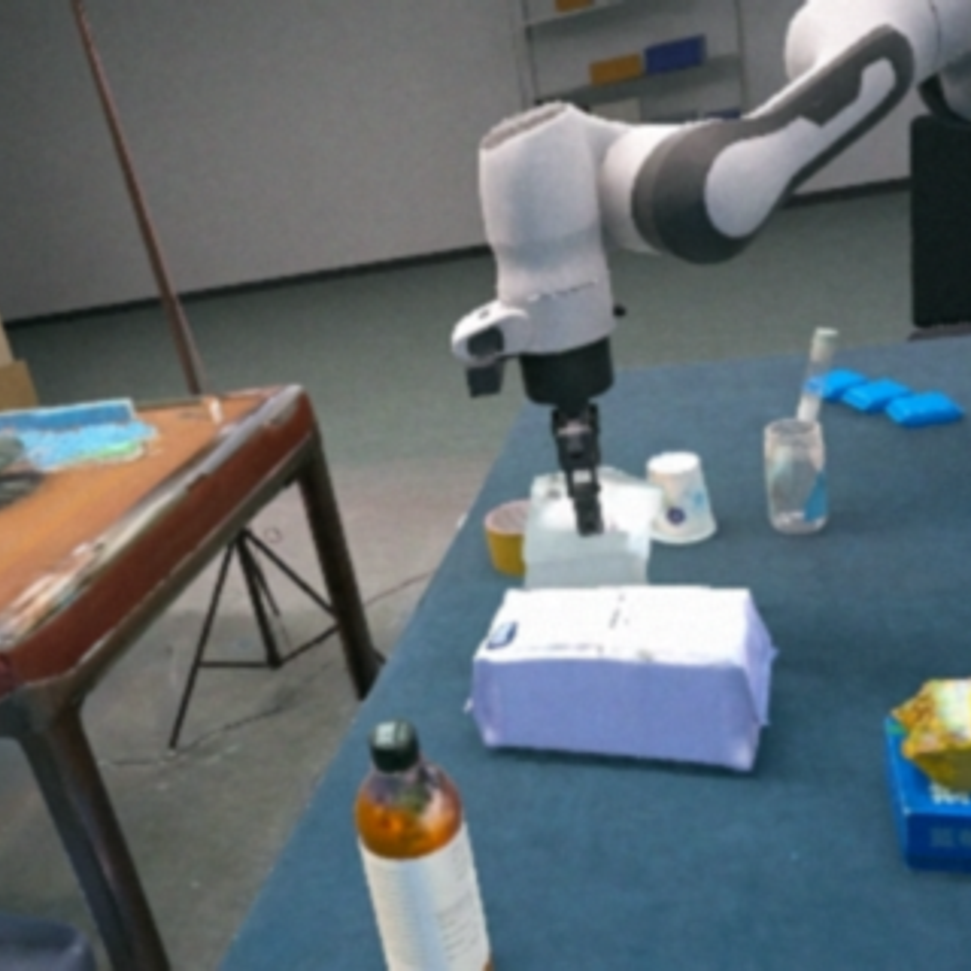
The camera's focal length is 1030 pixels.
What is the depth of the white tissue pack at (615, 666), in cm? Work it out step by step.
Physical span: about 22.3 cm
Edge pixels: (476, 653), (770, 682)
Span in the image = sqrt((770 - 476)^2 + (682 - 653)^2) = 295 px
Distance from the camera = focal length * physical span / span in the image = 1030 * 22.3 / 295 = 77.9 cm
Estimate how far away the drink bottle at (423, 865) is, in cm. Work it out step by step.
Physical span: about 6.4 cm
Edge pixels: (367, 876), (472, 856)
Span in the image = sqrt((472 - 367)^2 + (876 - 856)^2) = 107 px
Distance from the camera = focal length * physical span / span in the image = 1030 * 6.4 / 107 = 61.6 cm
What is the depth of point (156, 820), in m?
2.089
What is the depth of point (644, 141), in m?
0.764
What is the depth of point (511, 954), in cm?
67.4
